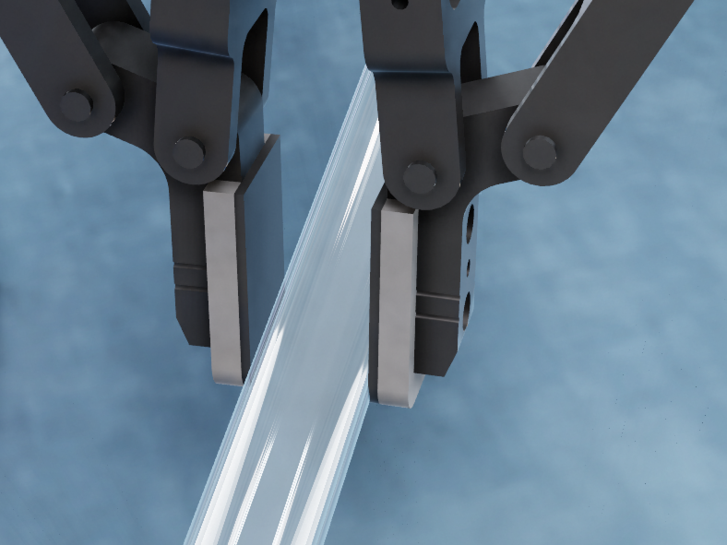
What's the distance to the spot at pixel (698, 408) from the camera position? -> approximately 44cm
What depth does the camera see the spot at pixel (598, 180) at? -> approximately 49cm
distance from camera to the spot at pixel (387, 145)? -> approximately 35cm
